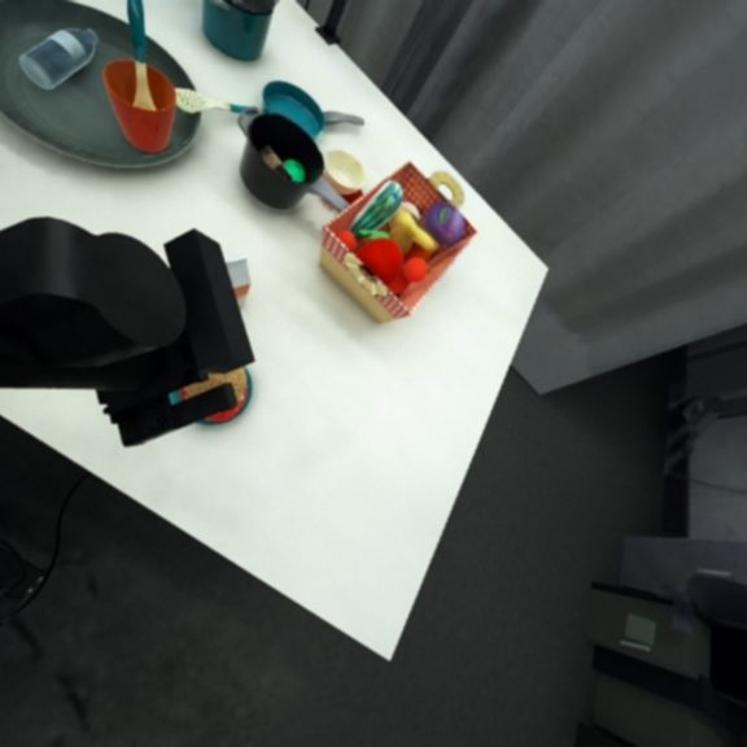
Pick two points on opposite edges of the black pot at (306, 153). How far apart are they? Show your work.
Actual size ≈ 13.2 cm
Edges: (245, 186), (317, 147)
Apparent size = √((317 - 245)² + (186 - 147)²) = 82 px
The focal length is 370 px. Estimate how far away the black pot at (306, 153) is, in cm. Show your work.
Depth = focal length · actual size / apparent size = 370 · 13.2 / 82 = 59.6 cm
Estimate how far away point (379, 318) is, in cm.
62.0
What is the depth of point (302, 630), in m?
1.131
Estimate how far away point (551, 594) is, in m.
1.639
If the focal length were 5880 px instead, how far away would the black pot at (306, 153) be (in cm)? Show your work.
Depth = focal length · actual size / apparent size = 5880 · 13.2 / 82 = 946.5 cm
